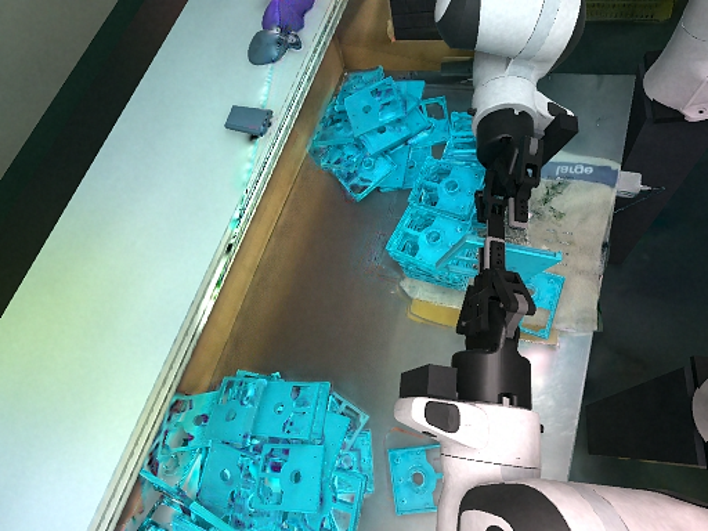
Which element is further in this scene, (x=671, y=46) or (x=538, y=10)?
(x=671, y=46)

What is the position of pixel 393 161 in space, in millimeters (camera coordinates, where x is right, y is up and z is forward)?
(86, 227, 912)

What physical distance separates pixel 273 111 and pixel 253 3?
0.918 feet

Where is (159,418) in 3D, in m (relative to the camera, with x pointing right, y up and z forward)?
(-0.243, -0.191, 0.525)

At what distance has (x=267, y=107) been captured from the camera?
0.660 m

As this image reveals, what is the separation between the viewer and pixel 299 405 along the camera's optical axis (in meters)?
0.758

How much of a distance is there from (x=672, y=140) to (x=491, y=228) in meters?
0.614

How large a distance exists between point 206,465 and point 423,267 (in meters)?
0.521

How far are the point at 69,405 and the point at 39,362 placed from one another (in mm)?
96

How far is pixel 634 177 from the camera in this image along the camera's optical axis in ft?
2.787

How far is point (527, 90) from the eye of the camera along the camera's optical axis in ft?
1.816

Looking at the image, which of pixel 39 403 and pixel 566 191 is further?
pixel 566 191

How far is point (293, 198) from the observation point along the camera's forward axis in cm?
99.3

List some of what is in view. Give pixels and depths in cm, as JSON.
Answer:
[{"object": "flat beige sheet", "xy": [588, 233], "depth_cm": 75.4}]

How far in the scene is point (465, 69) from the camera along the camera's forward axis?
3.161ft

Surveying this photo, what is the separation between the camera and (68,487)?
508 millimetres

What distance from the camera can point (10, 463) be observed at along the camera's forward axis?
544 millimetres

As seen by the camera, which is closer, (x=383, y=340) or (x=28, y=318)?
(x=28, y=318)
